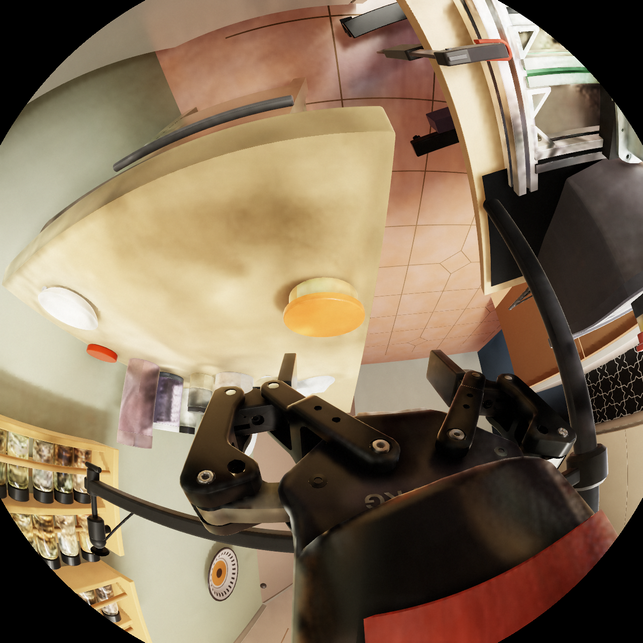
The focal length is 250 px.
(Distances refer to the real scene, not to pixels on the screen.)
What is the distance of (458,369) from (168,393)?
56.8 cm

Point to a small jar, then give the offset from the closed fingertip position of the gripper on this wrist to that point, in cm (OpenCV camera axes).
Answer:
(201, 384), offset (-28.2, 11.0, 31.6)

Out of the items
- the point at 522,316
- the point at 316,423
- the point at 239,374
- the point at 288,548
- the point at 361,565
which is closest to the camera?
the point at 361,565

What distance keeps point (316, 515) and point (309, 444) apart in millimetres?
42

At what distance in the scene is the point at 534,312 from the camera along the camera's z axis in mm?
1298

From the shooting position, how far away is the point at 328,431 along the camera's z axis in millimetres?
72

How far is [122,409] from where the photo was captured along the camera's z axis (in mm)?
366

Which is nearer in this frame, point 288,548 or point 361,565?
point 361,565

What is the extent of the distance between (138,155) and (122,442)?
47.0 centimetres

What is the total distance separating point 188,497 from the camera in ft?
0.167

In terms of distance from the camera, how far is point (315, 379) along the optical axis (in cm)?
52.8

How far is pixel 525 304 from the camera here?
1.404 meters

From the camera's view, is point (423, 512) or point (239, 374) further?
point (239, 374)

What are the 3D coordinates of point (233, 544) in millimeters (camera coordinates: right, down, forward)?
(-72, 183, 141)

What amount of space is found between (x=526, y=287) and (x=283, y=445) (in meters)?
1.962

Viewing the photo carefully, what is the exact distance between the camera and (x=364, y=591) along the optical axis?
0.020 meters

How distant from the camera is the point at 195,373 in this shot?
491 millimetres

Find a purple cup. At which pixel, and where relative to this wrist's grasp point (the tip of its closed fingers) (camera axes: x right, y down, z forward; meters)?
(142, 398), offset (-0.377, 0.126, 0.226)

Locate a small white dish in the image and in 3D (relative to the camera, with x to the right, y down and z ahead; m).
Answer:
(65, 308), at (-0.365, -0.018, 0.227)

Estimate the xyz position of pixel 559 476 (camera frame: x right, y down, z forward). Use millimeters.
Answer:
(47, 30, 27)
